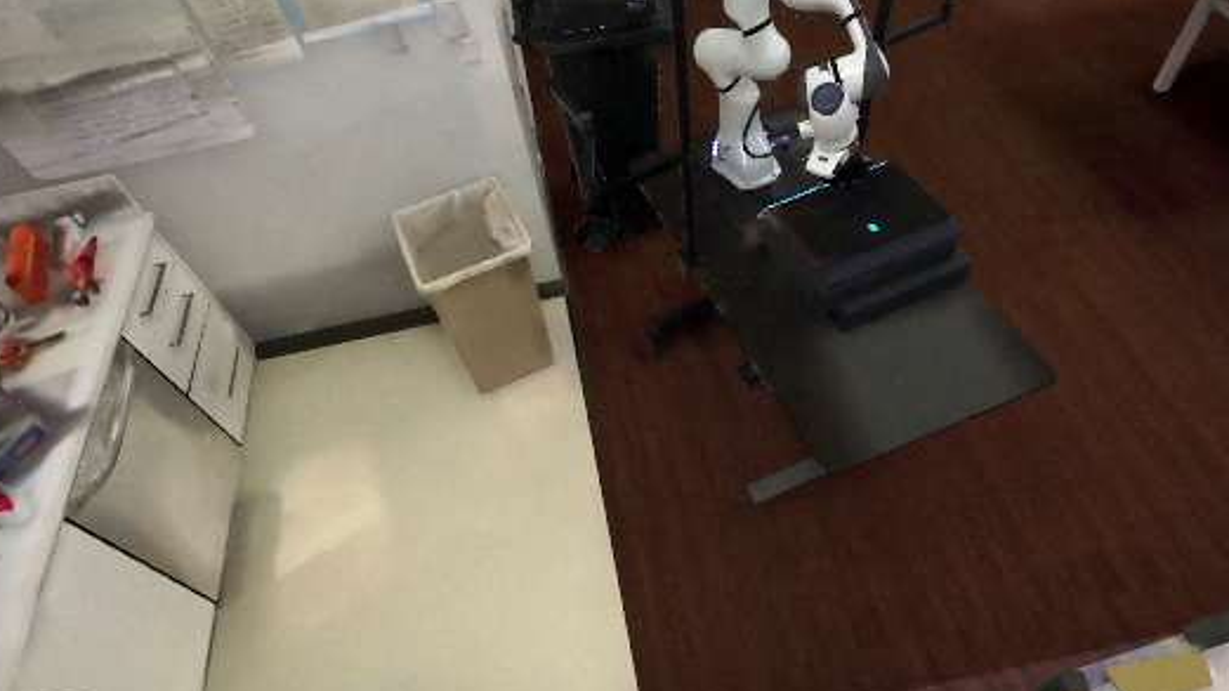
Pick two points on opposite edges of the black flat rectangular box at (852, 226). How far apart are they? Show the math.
Real size ~ 37.5 cm
Edge pixels: (795, 250), (931, 195)
Size in the image = sqrt((931 - 795)**2 + (250 - 195)**2) = 147 px
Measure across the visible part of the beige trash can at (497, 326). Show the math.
Real size ~ 33.9 cm
Edge pixels: (453, 346), (542, 307)
Size in the image = sqrt((542 - 453)**2 + (346 - 307)**2) = 97 px
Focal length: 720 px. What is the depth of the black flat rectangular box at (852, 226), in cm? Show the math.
Depth = focal length * real size / size in the image = 720 * 37.5 / 147 = 183.7 cm
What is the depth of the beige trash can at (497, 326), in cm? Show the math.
Depth = focal length * real size / size in the image = 720 * 33.9 / 97 = 251.6 cm
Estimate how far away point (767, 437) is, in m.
2.541
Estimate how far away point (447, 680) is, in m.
2.182
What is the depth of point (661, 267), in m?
3.085
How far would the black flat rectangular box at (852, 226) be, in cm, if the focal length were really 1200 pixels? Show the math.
Depth = focal length * real size / size in the image = 1200 * 37.5 / 147 = 306.1 cm
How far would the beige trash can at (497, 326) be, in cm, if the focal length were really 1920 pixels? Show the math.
Depth = focal length * real size / size in the image = 1920 * 33.9 / 97 = 671.0 cm
